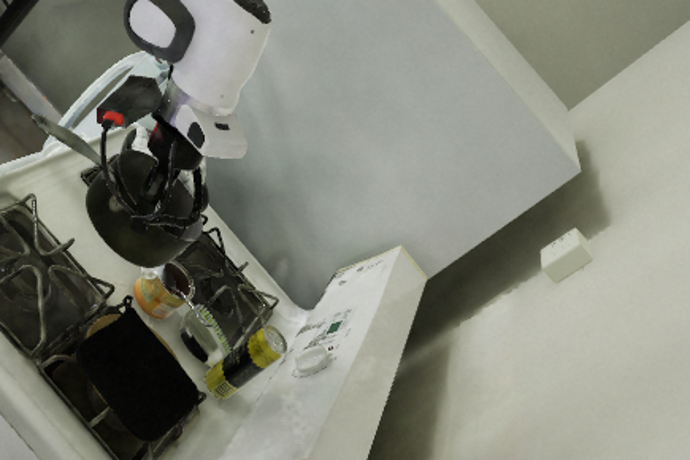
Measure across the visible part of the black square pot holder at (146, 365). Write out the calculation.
True size ≈ 17.2 cm
Opposite edges: (103, 328), (175, 424)
Apparent size = sqrt((175 - 103)^2 + (424 - 328)^2) = 120 px
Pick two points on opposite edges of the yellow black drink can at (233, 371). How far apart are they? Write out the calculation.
True size ≈ 15.8 cm
Opposite edges: (207, 392), (282, 334)
Apparent size = sqrt((282 - 207)^2 + (392 - 334)^2) = 95 px
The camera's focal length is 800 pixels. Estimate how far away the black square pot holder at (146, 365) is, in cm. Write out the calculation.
Depth = focal length * true size / apparent size = 800 * 17.2 / 120 = 114.7 cm
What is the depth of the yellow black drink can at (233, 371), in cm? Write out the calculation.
Depth = focal length * true size / apparent size = 800 * 15.8 / 95 = 133.1 cm
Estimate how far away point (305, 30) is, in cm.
156.4
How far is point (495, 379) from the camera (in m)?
1.287
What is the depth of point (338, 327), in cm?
130.3
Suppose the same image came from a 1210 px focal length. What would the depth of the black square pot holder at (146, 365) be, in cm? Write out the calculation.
Depth = focal length * true size / apparent size = 1210 * 17.2 / 120 = 173.4 cm
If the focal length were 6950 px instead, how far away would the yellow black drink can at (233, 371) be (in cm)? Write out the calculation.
Depth = focal length * true size / apparent size = 6950 * 15.8 / 95 = 1155.9 cm
